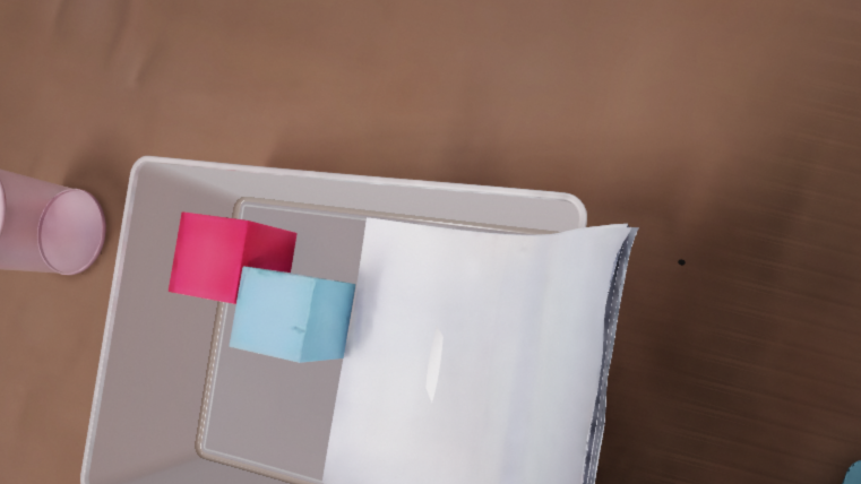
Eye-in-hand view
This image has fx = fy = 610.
To fit around the blue block @ [312, 310], the fingers should spread 3.3 inches.
The pink clear plastic cup @ [31, 233] has a depth from the camera of 19.7 inches.
